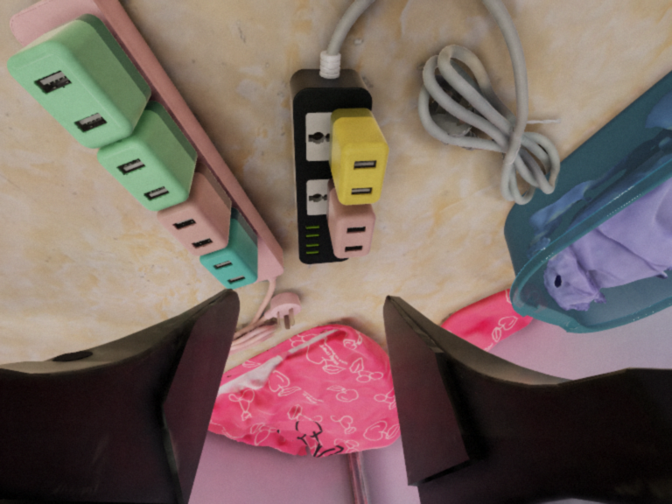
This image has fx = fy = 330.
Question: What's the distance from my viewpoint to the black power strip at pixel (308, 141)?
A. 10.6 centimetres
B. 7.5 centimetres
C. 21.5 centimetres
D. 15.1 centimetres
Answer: C

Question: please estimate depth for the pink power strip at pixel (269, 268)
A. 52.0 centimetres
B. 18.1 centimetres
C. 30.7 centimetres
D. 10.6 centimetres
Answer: C

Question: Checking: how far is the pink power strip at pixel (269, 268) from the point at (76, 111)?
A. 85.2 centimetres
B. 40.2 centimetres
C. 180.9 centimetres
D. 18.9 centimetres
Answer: D

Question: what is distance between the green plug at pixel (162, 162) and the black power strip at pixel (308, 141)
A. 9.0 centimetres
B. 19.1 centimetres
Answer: A

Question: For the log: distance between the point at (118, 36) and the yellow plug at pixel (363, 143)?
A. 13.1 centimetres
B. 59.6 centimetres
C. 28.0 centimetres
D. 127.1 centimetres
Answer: A

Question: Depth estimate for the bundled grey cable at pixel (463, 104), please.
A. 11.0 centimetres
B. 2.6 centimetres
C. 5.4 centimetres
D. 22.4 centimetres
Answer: D

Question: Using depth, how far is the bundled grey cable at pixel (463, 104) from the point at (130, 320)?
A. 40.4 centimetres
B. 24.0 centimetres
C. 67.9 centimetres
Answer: A

